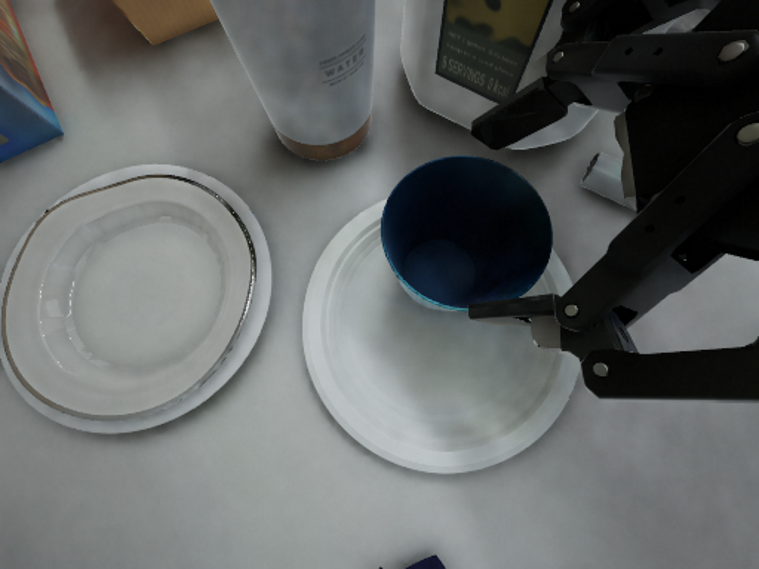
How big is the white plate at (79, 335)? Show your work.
True size ≈ 15.6 cm
Edges: (4, 297), (253, 297)
Size in pixels = 253 - 4 = 249 px
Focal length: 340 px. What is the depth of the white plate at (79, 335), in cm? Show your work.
Depth = focal length * true size / size in pixels = 340 * 15.6 / 249 = 21.3 cm
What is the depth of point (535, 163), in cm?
26.1
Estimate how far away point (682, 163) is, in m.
0.094
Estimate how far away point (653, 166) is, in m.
0.100
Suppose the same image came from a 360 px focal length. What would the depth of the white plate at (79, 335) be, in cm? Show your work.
Depth = focal length * true size / size in pixels = 360 * 15.6 / 249 = 22.6 cm
